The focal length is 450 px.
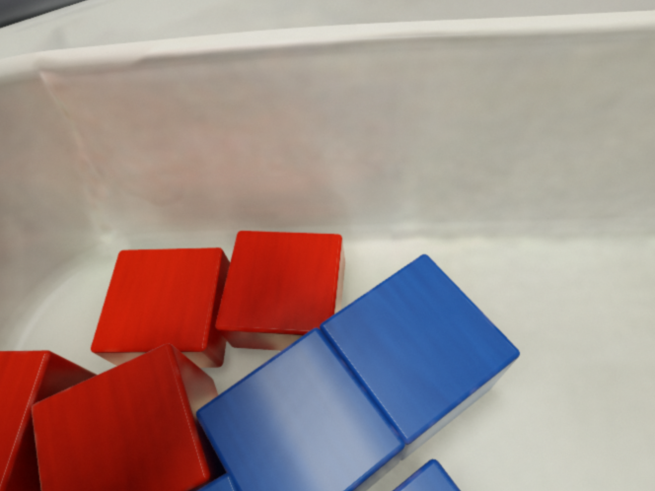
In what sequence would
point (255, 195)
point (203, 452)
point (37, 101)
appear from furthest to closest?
point (255, 195) > point (37, 101) > point (203, 452)

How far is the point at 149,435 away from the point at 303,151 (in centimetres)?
7.8

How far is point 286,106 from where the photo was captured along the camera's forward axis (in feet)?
0.380

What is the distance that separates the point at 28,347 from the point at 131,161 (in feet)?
0.218

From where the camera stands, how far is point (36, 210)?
135mm

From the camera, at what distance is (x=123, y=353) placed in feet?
0.395

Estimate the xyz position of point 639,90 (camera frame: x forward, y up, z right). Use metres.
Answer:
(0.106, 0.037, 0.074)

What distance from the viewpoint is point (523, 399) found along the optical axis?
11.7cm

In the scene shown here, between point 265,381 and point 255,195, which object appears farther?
point 255,195

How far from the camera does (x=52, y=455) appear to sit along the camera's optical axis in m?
0.092

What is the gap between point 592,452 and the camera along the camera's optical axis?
10.9 centimetres

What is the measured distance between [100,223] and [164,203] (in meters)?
0.023

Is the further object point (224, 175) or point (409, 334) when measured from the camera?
point (224, 175)

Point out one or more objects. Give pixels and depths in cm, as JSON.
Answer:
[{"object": "blue block", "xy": [397, 345], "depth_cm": 9.7}, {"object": "red block", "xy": [283, 268], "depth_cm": 12.7}]

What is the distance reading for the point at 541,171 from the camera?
4.95 inches

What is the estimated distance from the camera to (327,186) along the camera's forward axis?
0.442 ft

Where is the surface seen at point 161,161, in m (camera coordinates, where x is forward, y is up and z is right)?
(0.129, 0.023, -0.046)

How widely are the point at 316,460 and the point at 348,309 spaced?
0.106 feet
